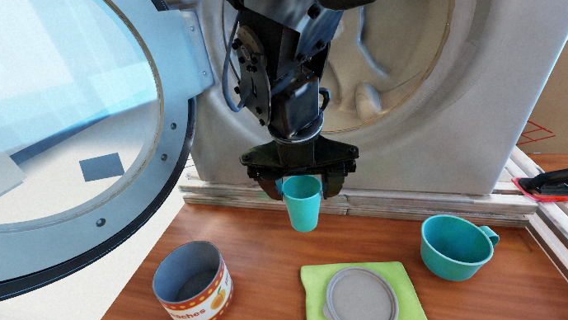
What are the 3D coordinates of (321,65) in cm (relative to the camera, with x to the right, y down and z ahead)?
(2.2, -5.5, 14.2)

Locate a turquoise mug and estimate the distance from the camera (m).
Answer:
(445, 248), 0.271 m

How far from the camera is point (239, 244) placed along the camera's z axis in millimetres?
313

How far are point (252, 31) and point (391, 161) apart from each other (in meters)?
0.23

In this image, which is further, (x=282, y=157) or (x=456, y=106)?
(x=456, y=106)

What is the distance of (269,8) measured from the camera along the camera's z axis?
0.233 feet

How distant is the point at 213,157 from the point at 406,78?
0.871 feet

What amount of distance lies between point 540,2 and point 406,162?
16.2 centimetres

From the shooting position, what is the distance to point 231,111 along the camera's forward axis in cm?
30.0

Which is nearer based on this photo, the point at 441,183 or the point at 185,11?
the point at 185,11

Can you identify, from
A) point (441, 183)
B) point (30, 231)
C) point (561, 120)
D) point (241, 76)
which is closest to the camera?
point (241, 76)

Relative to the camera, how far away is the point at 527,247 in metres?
0.27

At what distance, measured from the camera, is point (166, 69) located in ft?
0.74

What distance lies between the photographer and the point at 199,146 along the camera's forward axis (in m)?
0.33

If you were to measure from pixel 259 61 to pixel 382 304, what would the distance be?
238 millimetres

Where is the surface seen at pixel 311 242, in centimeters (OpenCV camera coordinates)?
(3.4, 10.3, 30.3)

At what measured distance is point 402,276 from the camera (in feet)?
0.82

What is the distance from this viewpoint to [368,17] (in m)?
0.31

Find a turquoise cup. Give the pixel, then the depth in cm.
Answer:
(299, 190), 27.6 cm
